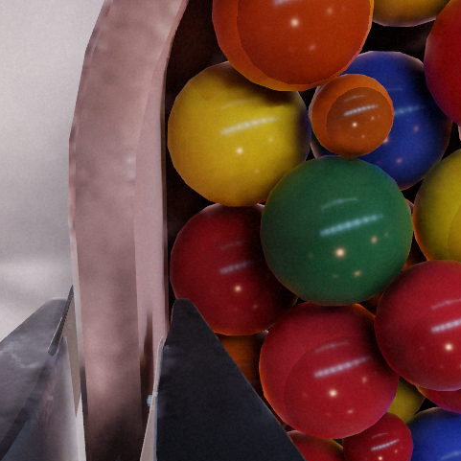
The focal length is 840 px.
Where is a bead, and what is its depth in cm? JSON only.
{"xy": [422, 320], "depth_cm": 8.8}
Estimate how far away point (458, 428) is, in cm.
11.1
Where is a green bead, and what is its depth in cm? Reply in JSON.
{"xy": [314, 209], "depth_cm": 9.0}
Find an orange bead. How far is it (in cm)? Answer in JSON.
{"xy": [344, 111], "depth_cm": 8.9}
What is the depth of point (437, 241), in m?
0.097
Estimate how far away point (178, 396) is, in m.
0.063
